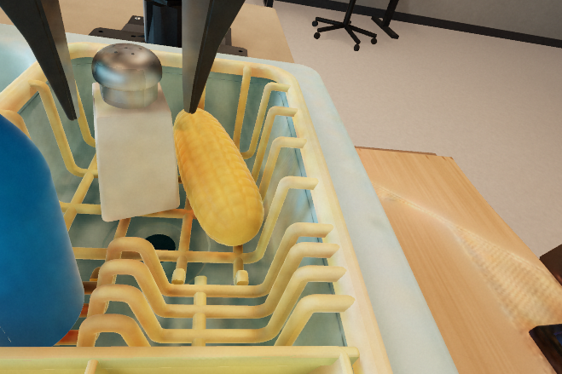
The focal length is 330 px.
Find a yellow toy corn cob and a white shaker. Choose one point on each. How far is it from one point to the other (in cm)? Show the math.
Yellow toy corn cob: at (229, 217), depth ≈ 13.4 cm
White shaker: at (119, 138), depth ≈ 13.0 cm
Offset across the image ≈ 5.4 cm
Depth offset = 13.4 − 13.0 = 0.4 cm
Straight-line distance = √(offset across the image² + depth offset²) = √(5.4² + 0.4²) = 5.4 cm
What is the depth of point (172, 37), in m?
0.383
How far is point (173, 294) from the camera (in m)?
0.120
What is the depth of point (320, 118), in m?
0.172
